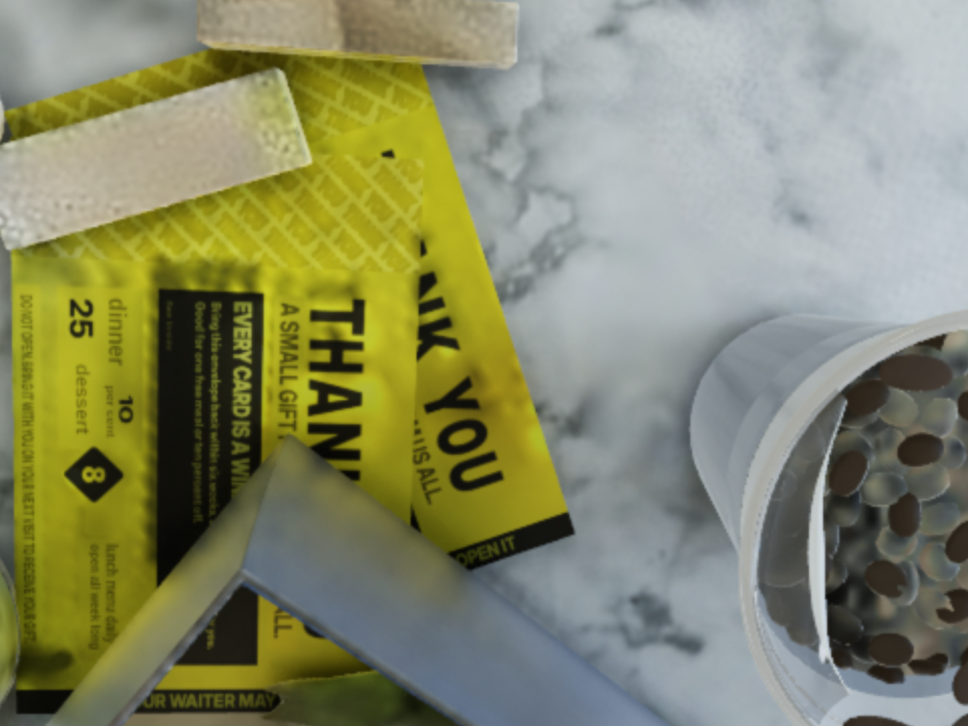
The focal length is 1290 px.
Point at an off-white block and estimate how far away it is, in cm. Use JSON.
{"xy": [254, 133], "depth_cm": 31.7}
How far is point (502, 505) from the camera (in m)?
0.36
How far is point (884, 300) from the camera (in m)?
0.37
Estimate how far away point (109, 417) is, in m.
0.34
